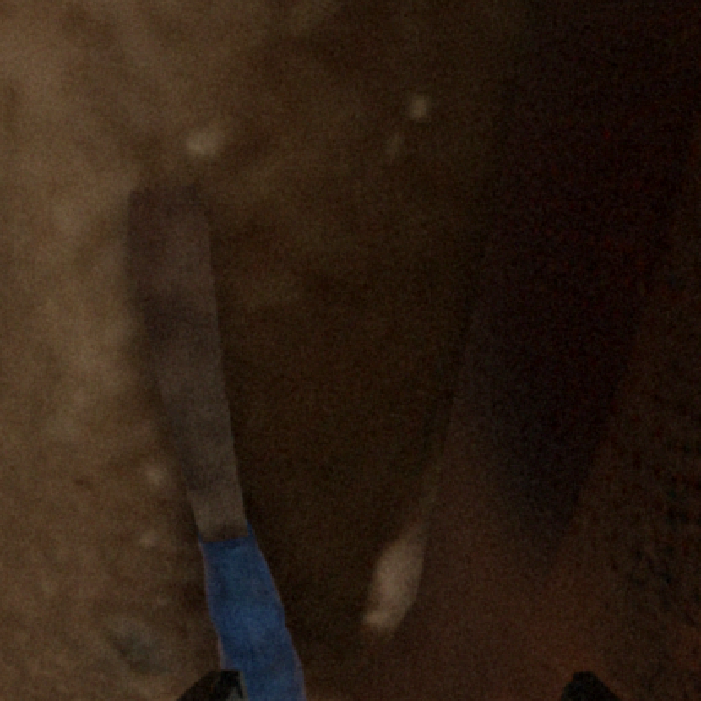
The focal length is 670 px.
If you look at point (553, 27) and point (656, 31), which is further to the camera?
point (553, 27)

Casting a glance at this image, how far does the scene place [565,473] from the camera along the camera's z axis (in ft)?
0.45

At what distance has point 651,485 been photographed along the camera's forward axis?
108 millimetres

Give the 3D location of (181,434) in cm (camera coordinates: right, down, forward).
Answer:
(-4.3, 2.2, 16.6)

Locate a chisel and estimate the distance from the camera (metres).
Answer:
(181,358), 0.158 metres

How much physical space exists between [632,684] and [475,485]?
77mm

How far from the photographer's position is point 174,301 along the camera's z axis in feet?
0.50

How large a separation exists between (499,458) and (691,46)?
10.8 centimetres

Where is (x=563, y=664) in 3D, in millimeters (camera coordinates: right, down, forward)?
(45, 72, 135)

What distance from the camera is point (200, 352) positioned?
0.16m

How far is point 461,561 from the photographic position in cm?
19.2

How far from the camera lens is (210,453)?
17.1cm

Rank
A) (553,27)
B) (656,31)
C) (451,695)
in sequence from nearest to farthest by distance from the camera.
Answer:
(656,31), (553,27), (451,695)

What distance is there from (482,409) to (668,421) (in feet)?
0.24

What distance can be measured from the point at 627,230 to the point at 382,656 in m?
0.20

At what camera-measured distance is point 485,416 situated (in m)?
0.17

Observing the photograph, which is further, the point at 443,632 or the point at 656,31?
the point at 443,632

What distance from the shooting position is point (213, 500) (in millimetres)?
177
